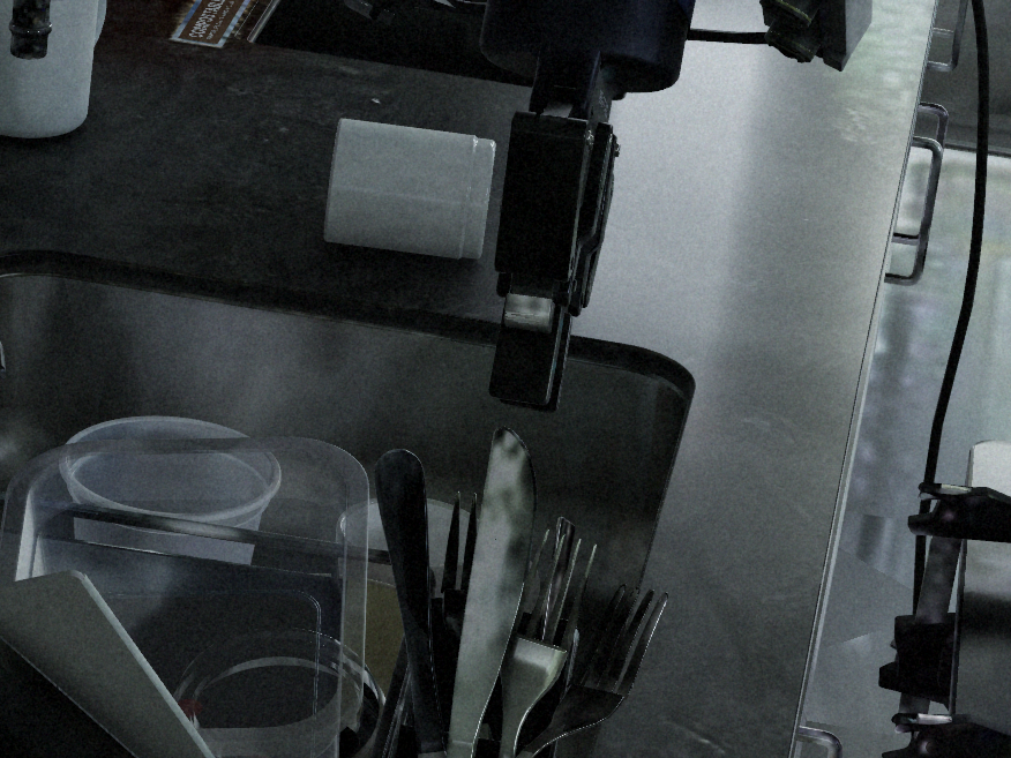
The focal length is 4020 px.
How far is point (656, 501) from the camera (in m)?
2.191
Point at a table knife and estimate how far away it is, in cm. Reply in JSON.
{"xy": [410, 485], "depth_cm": 146.4}
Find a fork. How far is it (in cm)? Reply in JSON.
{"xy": [537, 660], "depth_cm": 145.7}
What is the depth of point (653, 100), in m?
2.493
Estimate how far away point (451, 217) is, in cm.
220.3
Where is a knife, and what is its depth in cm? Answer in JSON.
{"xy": [514, 542], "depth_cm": 145.2}
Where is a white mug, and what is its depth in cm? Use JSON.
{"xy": [389, 181], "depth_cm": 220.0}
